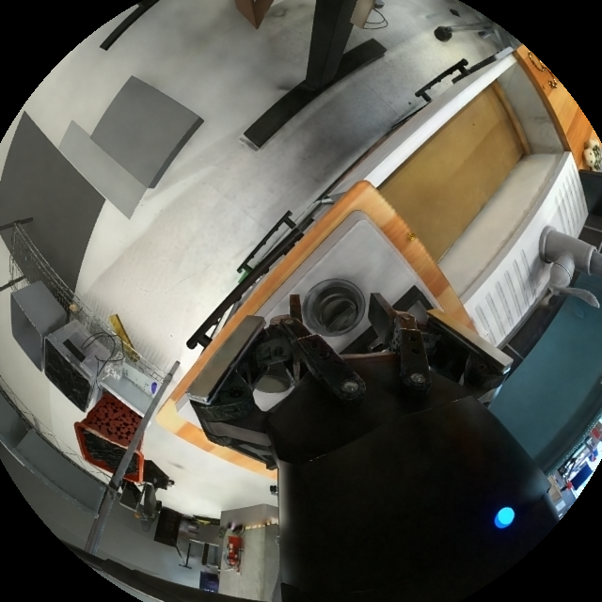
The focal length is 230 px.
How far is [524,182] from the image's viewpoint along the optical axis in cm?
20.0

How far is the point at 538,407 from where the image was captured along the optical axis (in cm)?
12.4

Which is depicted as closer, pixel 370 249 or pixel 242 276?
pixel 370 249

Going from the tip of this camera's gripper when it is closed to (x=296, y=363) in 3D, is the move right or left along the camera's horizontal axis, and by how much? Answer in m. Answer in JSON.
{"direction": "left", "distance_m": 0.027}

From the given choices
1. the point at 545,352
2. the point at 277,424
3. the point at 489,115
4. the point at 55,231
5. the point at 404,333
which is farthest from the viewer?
the point at 55,231

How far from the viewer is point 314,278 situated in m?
0.17

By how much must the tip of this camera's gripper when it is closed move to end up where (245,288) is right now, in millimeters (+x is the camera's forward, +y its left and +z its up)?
(78, 86, 16)

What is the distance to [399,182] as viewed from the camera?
229 mm

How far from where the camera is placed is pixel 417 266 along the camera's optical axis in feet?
0.61

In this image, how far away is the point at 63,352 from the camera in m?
0.54

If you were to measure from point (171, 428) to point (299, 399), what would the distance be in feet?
1.01

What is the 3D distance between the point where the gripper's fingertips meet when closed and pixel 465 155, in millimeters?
282

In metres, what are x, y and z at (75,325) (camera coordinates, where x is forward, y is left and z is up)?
(0.650, 0.938, -0.104)

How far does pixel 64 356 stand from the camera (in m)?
0.53

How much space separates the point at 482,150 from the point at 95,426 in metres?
1.24

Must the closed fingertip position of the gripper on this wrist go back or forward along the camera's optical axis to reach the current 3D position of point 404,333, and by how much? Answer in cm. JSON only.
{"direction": "back", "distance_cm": 7.1}

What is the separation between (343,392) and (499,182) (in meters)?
0.40

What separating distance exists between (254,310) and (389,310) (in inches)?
4.44

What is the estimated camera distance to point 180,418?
0.26m

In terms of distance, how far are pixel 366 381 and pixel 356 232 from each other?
0.363 ft

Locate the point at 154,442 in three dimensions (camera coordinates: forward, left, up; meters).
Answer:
(1.222, 1.040, -1.006)

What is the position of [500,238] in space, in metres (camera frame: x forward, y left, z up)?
(0.206, -0.245, 0.077)

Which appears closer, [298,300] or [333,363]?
[333,363]

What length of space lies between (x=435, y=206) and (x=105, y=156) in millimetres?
1066

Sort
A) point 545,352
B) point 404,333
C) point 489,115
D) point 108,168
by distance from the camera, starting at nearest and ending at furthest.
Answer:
point 404,333 → point 545,352 → point 489,115 → point 108,168

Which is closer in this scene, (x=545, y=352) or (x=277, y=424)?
(x=277, y=424)

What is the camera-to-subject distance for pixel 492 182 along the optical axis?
0.779 ft
